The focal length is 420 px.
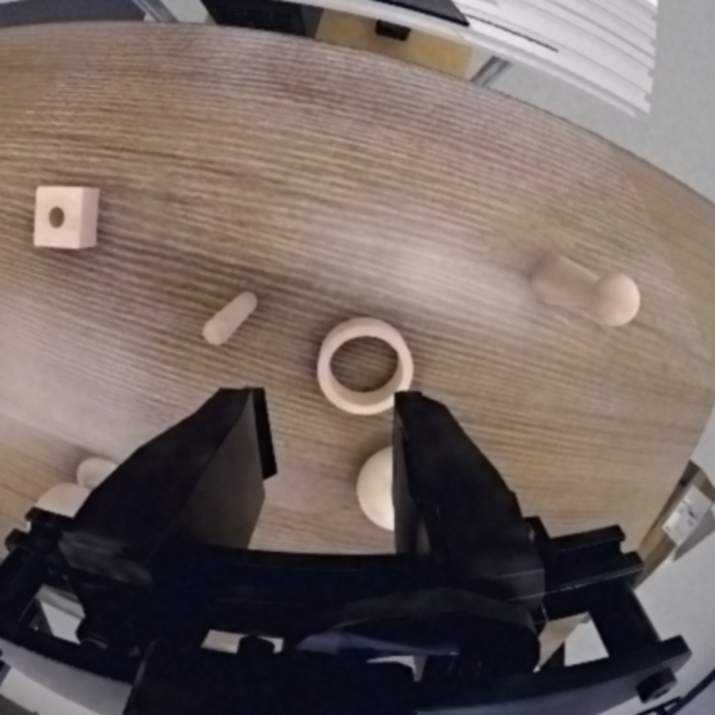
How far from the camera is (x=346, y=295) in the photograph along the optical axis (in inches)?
7.13

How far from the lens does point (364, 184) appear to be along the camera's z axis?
0.543ft

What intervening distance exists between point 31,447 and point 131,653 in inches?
9.50

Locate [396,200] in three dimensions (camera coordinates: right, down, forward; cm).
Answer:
(1.7, -6.7, 16.8)

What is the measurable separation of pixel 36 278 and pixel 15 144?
75 mm

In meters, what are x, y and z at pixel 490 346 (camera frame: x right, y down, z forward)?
(0.063, -0.005, 0.191)

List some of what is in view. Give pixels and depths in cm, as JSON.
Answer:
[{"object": "wooden square block", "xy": [58, 216], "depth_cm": 15.6}, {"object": "wooden ring", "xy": [372, 326], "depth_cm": 17.0}, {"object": "thin wooden dowel", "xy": [224, 329], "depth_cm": 13.3}]

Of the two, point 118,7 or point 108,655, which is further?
point 118,7

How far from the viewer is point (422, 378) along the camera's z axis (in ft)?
0.640

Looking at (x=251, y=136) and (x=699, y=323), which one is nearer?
(x=251, y=136)

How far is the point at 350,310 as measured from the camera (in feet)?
0.601

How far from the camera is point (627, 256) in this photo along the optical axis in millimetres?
179

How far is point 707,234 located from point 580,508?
0.184m

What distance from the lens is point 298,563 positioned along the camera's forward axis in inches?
2.12

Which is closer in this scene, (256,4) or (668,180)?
(668,180)

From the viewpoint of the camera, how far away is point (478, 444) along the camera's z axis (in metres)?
0.208

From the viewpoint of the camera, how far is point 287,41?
143 mm

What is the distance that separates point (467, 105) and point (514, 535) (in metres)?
0.173
